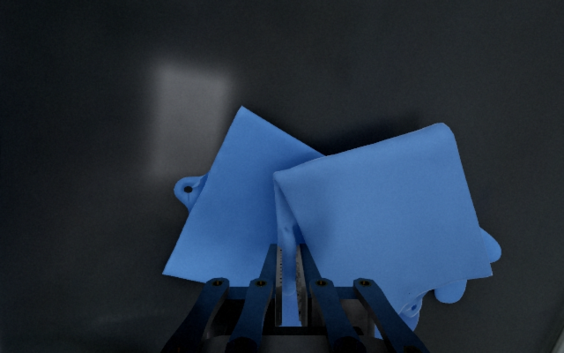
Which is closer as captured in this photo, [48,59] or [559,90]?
[48,59]

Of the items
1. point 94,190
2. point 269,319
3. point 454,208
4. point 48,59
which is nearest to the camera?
point 269,319

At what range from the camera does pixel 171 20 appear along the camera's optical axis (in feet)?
0.565

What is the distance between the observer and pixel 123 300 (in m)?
0.215

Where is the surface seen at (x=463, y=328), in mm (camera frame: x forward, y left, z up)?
(330, -201, -168)

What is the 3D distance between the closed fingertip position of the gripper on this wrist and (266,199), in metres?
0.046

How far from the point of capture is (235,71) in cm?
18.9

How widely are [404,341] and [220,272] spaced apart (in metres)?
0.152

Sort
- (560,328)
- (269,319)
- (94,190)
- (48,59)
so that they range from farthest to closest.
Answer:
(560,328) → (94,190) → (48,59) → (269,319)

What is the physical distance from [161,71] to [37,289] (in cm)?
16.5

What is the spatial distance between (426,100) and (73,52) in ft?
0.777

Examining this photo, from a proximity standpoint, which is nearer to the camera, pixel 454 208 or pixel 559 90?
pixel 454 208

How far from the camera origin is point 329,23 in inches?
7.70

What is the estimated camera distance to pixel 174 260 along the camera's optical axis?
0.697 feet

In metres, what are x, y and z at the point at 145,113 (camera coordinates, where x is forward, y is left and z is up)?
(0.183, 0.084, 0.039)

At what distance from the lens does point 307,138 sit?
21.5 centimetres

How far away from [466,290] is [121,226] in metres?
0.332

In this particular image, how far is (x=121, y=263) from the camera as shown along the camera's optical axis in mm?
207

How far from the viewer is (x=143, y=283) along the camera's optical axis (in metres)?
0.215

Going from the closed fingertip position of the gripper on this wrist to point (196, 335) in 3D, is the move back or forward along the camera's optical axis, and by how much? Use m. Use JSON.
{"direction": "back", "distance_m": 0.096}

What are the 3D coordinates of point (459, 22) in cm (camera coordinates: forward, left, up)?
(22.0, -13.1, 11.3)

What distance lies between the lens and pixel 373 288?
135mm

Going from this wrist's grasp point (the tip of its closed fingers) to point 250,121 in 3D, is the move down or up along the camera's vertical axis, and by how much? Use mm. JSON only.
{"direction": "up", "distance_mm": 93}

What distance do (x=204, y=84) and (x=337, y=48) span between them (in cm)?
9.3

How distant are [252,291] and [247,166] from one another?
94 millimetres

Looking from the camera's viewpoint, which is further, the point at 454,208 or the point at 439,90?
the point at 439,90

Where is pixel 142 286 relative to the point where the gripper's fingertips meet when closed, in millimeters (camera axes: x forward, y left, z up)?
(17, 106, -22)
